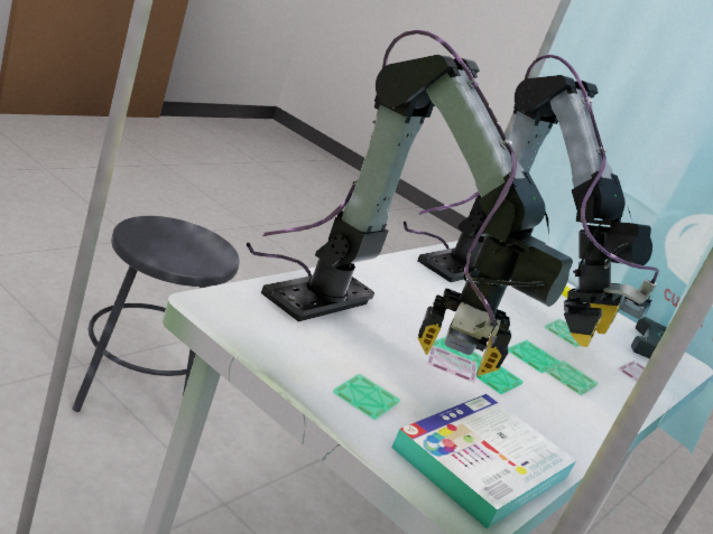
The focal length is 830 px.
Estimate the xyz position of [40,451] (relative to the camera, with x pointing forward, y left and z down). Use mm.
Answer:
(1345, 512, 300)

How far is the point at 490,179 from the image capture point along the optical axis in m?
1.143

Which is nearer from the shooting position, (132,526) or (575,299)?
(575,299)

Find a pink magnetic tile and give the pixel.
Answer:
(444, 361)

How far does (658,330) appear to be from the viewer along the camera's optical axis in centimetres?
173.5

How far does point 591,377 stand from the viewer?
149.6cm

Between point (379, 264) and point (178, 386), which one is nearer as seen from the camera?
point (379, 264)

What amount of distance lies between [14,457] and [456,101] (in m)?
1.339

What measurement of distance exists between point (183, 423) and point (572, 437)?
61.3cm

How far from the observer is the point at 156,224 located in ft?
6.970

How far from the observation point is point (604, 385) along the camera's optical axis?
4.874ft

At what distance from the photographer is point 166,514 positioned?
55.20 inches

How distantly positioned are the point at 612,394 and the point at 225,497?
0.988 m

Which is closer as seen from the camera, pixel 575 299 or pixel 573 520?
pixel 573 520

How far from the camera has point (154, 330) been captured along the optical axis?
254.0 centimetres

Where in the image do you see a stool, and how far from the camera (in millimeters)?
[191, 259], 2016 millimeters

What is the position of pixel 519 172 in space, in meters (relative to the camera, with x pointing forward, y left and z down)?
(1.158, -0.227, -0.131)

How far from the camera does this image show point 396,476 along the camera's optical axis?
1043 mm

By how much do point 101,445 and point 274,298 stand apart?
0.911 m

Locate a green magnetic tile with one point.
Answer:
(366, 389)
